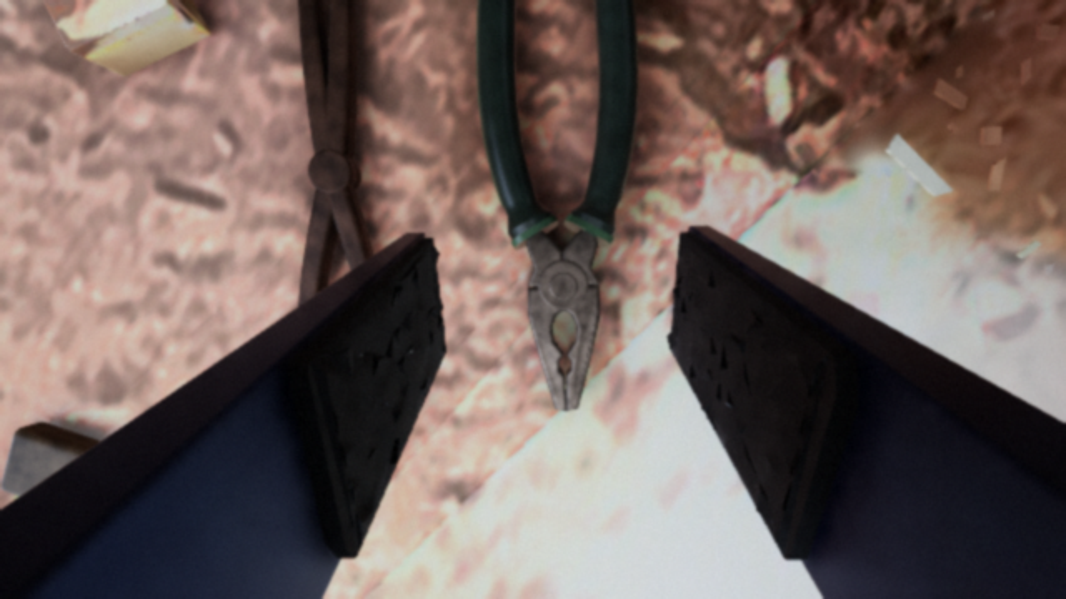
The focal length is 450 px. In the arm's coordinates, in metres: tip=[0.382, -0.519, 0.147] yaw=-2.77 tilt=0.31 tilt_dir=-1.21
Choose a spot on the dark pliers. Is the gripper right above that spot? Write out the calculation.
Dark pliers: at (340, 212)
Spot straight below the gripper: (552, 285)
Offset right in the picture ~ -0.075 m
Offset up in the picture ~ 0.028 m
Picture right, in the arm's axes = (cos(yaw), sin(yaw)) = (cos(-2.77), sin(-2.77)) = (-0.932, -0.363)
Picture up, in the arm's axes = (-sin(yaw), cos(yaw)) = (0.363, -0.932)
Move = offset right * picture right + offset up * picture up = -0.075 * (-0.932, -0.363) + 0.028 * (0.363, -0.932) = (0.080, 0.001) m
Target = tip + move = (0.382, -0.519) + (0.080, 0.001) = (0.462, -0.518) m
Distance to move = sqrt(0.080**2 + 0.001**2) = 0.080 m
Lined up (within 0.02 m)? 0.080 >= 0.02, so no
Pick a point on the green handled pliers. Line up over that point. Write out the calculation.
Green handled pliers: at (610, 168)
Spot straight below the gripper: (552, 285)
Offset right in the picture ~ 0.021 m
Offset up in the picture ~ 0.039 m
Picture right, in the arm's axes = (cos(yaw), sin(yaw)) = (cos(-2.77), sin(-2.77)) = (-0.932, -0.363)
Picture up, in the arm's axes = (-sin(yaw), cos(yaw)) = (0.363, -0.932)
Move = offset right * picture right + offset up * picture up = 0.021 * (-0.932, -0.363) + 0.039 * (0.363, -0.932) = (-0.005, -0.044) m
Target = tip + move = (0.382, -0.519) + (-0.005, -0.044) = (0.377, -0.563) m
Distance to move = sqrt((-0.005)**2 + (-0.044)**2) = 0.044 m
Lined up to begin with (within 0.02 m)? 0.044 >= 0.02, so no
